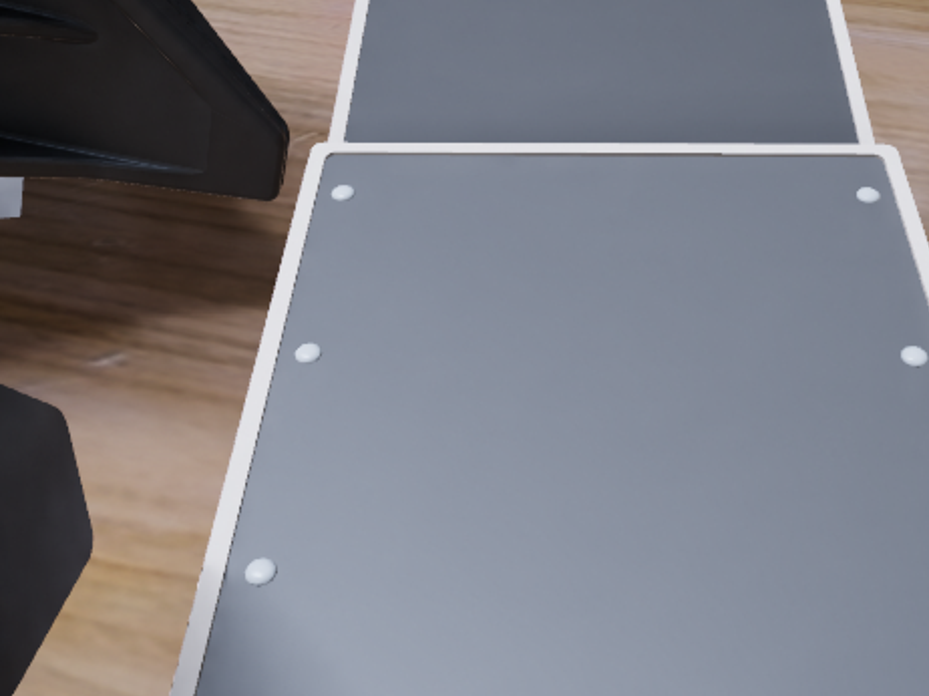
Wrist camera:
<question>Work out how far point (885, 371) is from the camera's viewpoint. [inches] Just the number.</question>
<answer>3.8</answer>
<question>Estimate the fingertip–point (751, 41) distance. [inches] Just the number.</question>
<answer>3.1</answer>
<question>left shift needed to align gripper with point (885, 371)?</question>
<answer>no</answer>
